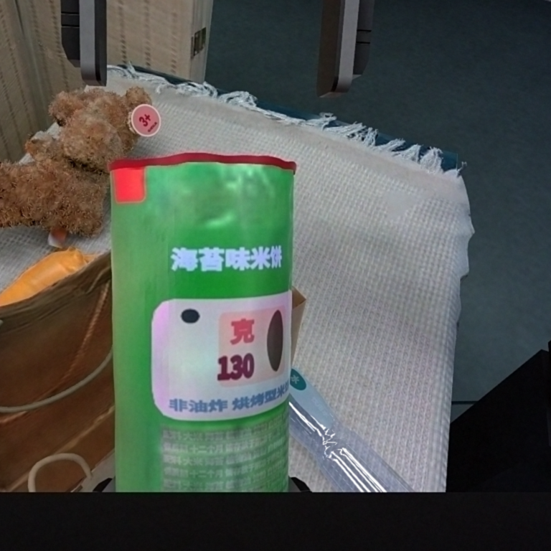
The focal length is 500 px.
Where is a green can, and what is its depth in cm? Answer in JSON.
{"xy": [179, 252], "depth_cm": 14.5}
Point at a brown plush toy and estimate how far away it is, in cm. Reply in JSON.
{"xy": [80, 158], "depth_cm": 66.3}
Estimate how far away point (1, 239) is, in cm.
72.7
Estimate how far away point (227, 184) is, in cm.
14.3
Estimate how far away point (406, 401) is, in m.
0.610
